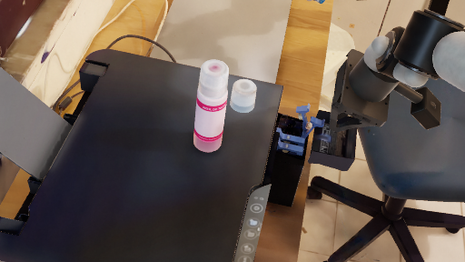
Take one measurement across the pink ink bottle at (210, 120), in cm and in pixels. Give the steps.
True size ≈ 3.6 cm
Endpoints: (195, 119), (224, 122)
Size in the image = sqrt((224 - 195)^2 + (122 - 119)^2) = 29 px
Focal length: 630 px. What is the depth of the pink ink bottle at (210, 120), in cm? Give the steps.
Depth = focal length * true size / size in the image = 630 * 3.6 / 29 = 78.2 cm
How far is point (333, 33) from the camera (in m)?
1.940
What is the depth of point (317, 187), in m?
2.024
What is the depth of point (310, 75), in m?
1.226
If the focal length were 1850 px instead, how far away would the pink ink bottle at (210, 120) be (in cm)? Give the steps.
Depth = focal length * true size / size in the image = 1850 * 3.6 / 29 = 229.7 cm
